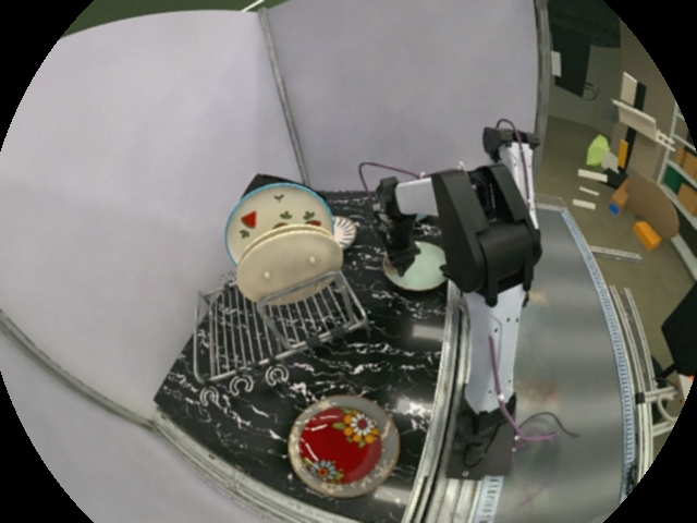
A string stretched from the red flowered plate at (346, 460) to the silver metal dish rack at (309, 344) would measure twenty-five centimetres.
The depth of the silver metal dish rack at (309, 344) is fifty-one centimetres.
In the real scene, the spot at pixel (289, 155) and the round plate at (259, 269) are separated by ninety centimetres, point to point.
Out of the spot at pixel (474, 121) and the red flowered plate at (346, 460), the one further from the camera is the spot at pixel (474, 121).
Measured from the camera, the round plate at (259, 269) is thirty-five centimetres away.
